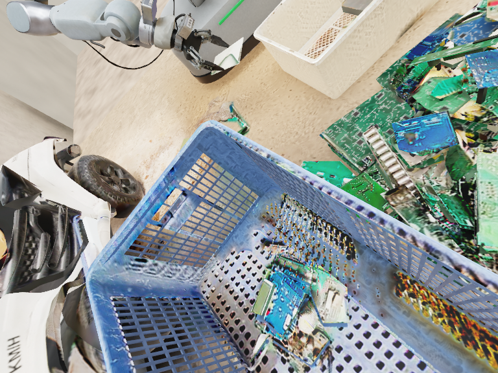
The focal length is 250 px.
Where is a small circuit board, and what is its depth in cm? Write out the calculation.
Location: (308, 333)
Edge pixels: (291, 352), (320, 321)
Apparent span = sqrt((320 - 291)**2 + (352 - 321)**2) = 42 px
Actual span ~ 8.9 cm
Depth = focal length * actual span / apparent span = 250 * 8.9 / 42 = 53.0 cm
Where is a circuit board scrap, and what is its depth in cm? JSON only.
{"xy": [425, 50], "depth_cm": 60.9}
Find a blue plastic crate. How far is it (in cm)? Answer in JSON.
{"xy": [390, 329], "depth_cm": 46.1}
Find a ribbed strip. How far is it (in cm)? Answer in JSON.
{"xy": [375, 136], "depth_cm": 50.4}
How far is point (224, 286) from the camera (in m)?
0.68
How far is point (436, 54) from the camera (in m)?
0.51
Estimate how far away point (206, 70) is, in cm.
106.8
